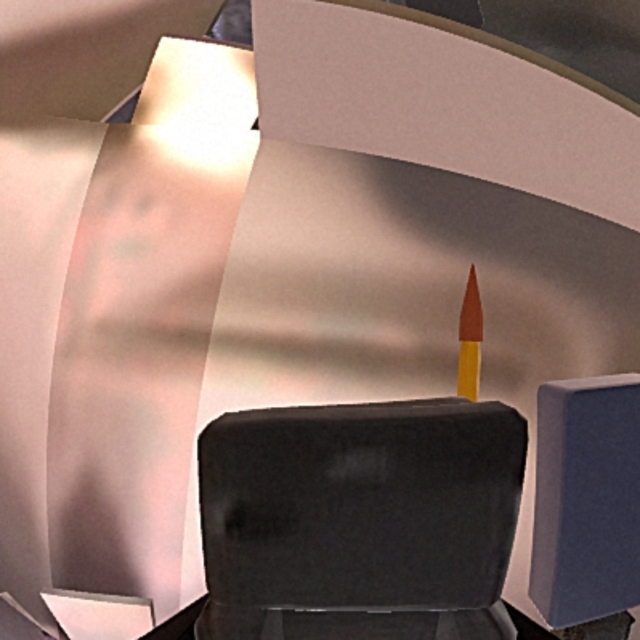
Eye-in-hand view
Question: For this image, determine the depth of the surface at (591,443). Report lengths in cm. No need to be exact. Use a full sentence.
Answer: The depth of the surface at (591,443) is 11 cm.

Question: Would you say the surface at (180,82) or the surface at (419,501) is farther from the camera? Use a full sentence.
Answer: Of the surface at (180,82) and the surface at (419,501), the camera is farther from the surface at (180,82).

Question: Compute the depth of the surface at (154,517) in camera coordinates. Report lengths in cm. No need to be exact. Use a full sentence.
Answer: The distance from the camera to the surface at (154,517) comes out to 15 cm.

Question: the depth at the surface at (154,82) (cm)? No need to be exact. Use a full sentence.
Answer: The surface at (154,82) appears at a camera distance of 14 cm.

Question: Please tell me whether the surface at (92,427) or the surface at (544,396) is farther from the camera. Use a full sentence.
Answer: Of the surface at (92,427) and the surface at (544,396), the more remote from the camera is the surface at (92,427).

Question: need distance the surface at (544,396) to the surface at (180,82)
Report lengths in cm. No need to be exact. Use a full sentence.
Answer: From the surface at (544,396) to the surface at (180,82) it is 16 cm.

